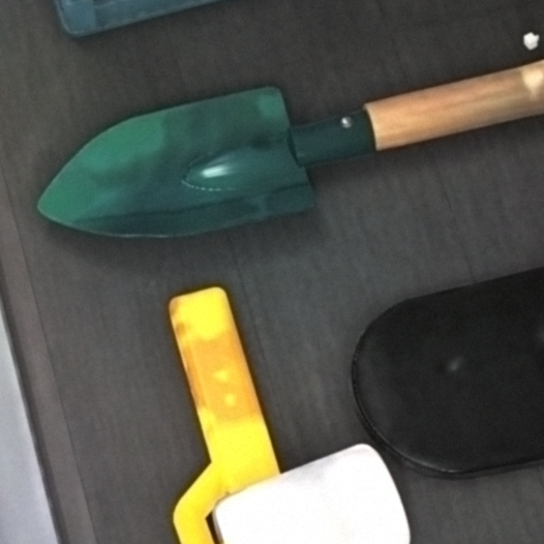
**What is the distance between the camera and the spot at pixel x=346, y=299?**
1082mm

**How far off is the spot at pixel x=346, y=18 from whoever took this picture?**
1151mm

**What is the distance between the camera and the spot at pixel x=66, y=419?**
1061mm

